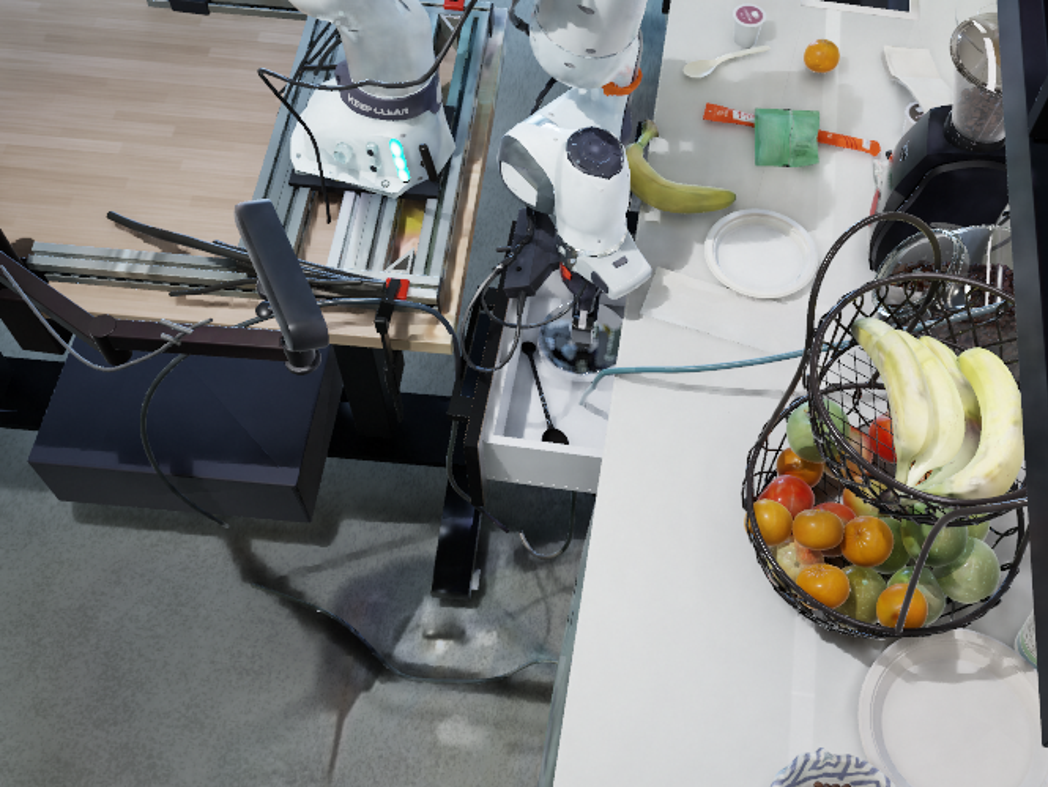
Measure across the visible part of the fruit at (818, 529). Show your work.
Actual size: about 5.4 cm
Opposite edges: (793, 529), (844, 529)
Apparent size = 844 - 793 = 51 px
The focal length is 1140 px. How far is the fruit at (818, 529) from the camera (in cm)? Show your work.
Distance from the camera = focal length * actual size / apparent size = 1140 * 5.4 / 51 = 120.7 cm
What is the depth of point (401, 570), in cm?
221.7
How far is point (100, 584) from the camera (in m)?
2.177
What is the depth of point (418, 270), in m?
1.496
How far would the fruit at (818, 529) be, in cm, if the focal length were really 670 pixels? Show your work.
Distance from the camera = focal length * actual size / apparent size = 670 * 5.4 / 51 = 70.9 cm
